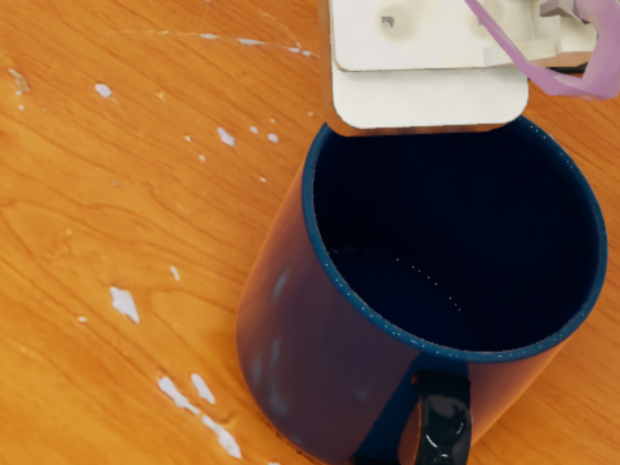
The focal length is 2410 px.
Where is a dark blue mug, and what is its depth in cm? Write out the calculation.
Pixel: (369, 349)
Endpoints: (291, 444), (529, 119)
Size in pixels = sqrt((529 - 291)**2 + (444 - 119)**2) = 403 px
True size ~ 11.5 cm
Distance = focal length * true size / size in pixels = 2410 * 11.5 / 403 = 68.8 cm
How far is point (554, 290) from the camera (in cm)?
69.6
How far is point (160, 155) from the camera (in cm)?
74.3
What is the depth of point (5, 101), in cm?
73.3
